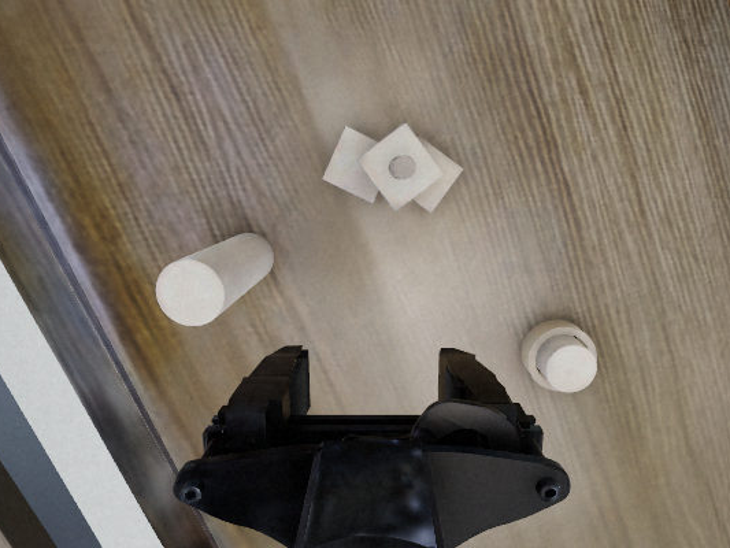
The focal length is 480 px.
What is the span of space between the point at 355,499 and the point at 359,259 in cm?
19.8

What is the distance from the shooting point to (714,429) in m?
0.303

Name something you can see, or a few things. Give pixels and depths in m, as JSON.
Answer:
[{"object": "short wooden cylinder", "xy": [569, 365], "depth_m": 0.266}, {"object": "light wooden ring", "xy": [532, 339], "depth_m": 0.285}, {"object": "cube", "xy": [406, 188], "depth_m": 0.223}, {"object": "tall wooden cylinder", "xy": [207, 282], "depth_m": 0.202}]

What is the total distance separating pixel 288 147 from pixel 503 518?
222mm

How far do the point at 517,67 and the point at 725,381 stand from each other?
235 mm

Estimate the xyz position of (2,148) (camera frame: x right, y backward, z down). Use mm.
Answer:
(-209, -281, -72)

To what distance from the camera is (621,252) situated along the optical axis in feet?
0.926

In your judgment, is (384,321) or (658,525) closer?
(384,321)

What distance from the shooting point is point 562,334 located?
0.919 ft

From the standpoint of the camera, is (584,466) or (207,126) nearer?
(207,126)

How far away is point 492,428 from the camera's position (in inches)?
5.01

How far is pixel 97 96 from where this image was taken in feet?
0.907

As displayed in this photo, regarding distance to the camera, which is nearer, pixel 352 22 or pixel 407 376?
pixel 352 22

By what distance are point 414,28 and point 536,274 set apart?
15.8cm

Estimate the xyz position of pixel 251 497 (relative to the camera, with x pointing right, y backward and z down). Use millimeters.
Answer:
(-29, -123, 57)

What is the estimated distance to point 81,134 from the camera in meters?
0.281

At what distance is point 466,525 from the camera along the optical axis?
123 millimetres

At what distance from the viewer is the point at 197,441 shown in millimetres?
320
